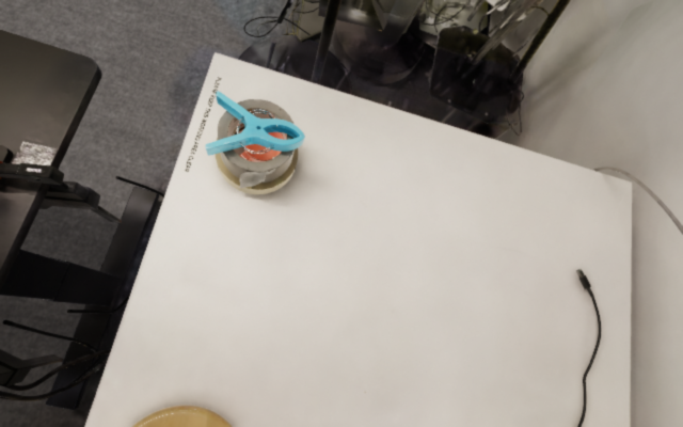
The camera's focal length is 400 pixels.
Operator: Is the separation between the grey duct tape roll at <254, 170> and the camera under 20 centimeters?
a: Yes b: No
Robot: b
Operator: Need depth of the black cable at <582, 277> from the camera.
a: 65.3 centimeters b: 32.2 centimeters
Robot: a
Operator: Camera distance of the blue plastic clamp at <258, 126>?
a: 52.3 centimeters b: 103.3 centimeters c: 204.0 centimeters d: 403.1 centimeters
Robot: a
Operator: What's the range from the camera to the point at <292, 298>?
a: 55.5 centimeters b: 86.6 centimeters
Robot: a
